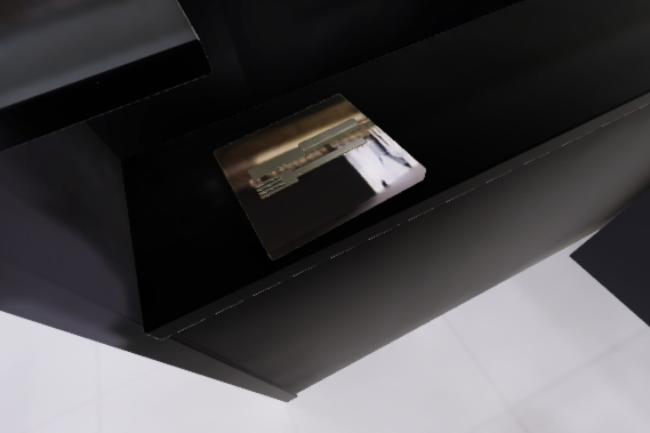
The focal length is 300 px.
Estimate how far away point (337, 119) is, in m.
0.373
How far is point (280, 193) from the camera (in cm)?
32.0
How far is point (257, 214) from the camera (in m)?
0.309
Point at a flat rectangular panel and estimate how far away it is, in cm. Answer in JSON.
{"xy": [336, 189], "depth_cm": 31.3}
